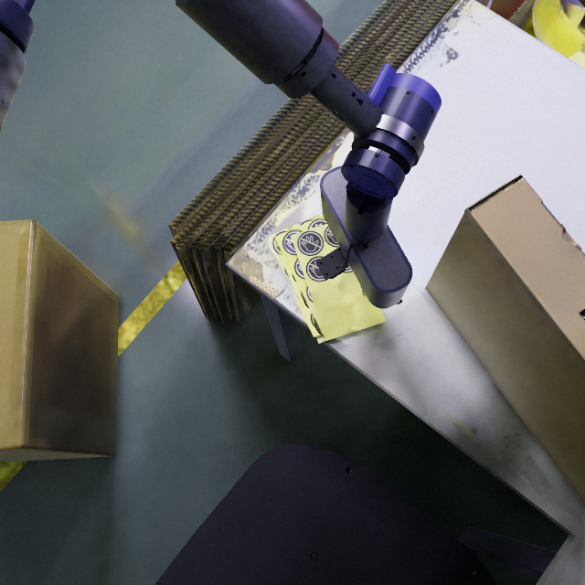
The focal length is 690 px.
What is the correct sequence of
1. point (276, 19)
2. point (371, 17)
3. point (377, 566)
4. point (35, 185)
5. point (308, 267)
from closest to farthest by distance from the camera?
1. point (276, 19)
2. point (308, 267)
3. point (371, 17)
4. point (377, 566)
5. point (35, 185)

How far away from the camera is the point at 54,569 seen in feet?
5.34

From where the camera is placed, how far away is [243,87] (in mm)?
1949

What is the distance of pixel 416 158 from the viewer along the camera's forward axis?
24.96 inches

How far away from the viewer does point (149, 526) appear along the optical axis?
5.395 feet

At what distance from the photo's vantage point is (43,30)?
202.7cm

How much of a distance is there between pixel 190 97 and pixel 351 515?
125.0 cm

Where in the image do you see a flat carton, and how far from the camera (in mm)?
[203, 275], 1223 mm

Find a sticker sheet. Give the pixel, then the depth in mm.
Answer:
(282, 242), 1036 mm

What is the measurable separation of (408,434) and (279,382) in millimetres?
340

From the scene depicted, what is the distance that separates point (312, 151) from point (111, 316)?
0.85 metres

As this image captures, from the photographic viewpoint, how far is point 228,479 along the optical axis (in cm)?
166.5

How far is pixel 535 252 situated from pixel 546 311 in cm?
6.1

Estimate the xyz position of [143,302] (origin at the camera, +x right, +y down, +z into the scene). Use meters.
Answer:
(-0.386, 0.025, 1.792)

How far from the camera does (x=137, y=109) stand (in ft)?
6.38

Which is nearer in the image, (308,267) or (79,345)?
(308,267)

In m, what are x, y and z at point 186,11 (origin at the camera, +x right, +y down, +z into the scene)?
(-0.081, -0.215, 0.527)

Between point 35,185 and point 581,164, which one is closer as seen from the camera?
point 581,164

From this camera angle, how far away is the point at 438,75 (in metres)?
1.11
